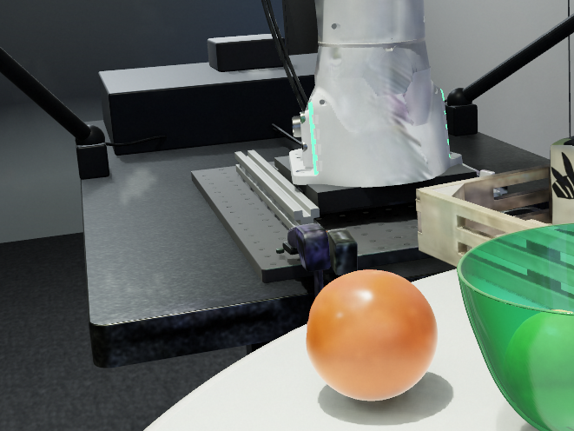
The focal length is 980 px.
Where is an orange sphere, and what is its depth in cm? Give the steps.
Position in the image: (360, 342)
Endpoints: (306, 335), (437, 335)
Size in pixels = 437 − 306 = 131 px
Physical size ≈ 7.0 cm
Distance from the camera = focal length × physical size ÷ size in pixels = 980 × 7.0 ÷ 131 = 52.4 cm
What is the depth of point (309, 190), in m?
0.99
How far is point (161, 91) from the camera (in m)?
1.49
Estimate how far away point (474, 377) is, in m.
0.55
